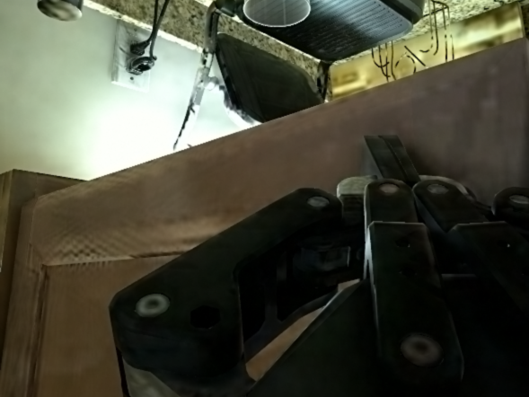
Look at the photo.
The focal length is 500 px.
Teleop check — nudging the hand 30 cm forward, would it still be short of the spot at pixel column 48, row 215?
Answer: No
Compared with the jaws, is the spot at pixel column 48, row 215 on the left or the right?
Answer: left
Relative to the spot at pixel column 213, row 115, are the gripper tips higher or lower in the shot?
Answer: Lower
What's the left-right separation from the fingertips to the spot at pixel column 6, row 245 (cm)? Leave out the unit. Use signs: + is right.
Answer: -26.5
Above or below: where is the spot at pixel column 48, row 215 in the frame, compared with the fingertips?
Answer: Below
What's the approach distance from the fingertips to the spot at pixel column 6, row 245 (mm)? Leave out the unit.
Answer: 201
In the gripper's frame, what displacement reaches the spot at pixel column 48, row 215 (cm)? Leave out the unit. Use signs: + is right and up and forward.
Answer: -21.4, -13.0, 18.2
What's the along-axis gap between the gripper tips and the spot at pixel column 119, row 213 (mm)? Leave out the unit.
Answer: 113
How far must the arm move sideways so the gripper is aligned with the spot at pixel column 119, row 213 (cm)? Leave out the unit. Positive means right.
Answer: -13.3
